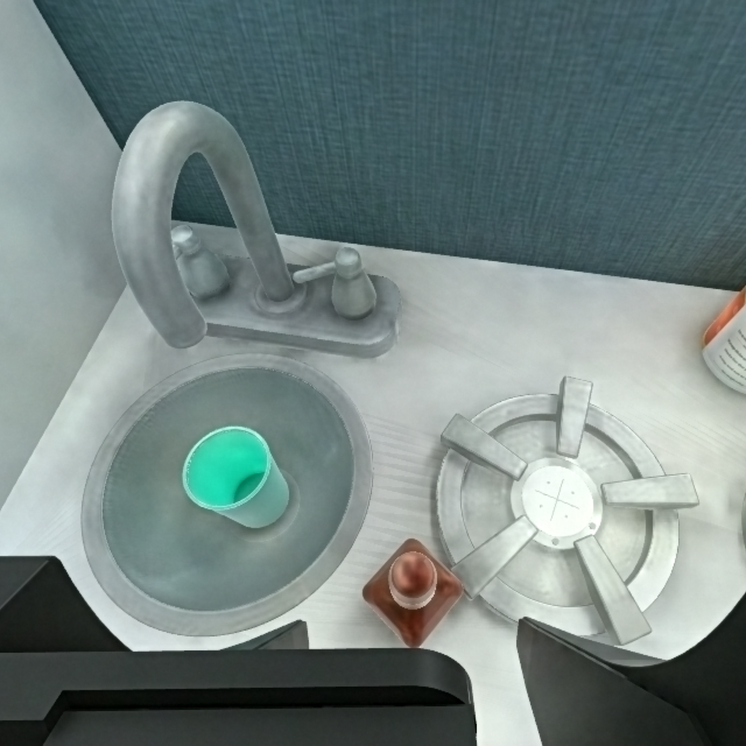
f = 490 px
> Say the depth of the spout.
A) 1779 millimeters
B) 831 millimeters
C) 388 millimeters
D) 181 millimeters
D
> I'd like to know the width of the reddish-brown bottle.
34 millimeters.
> Is the green cup more than 20 millimeters wide, edge to edge?
A) Yes
B) No
A
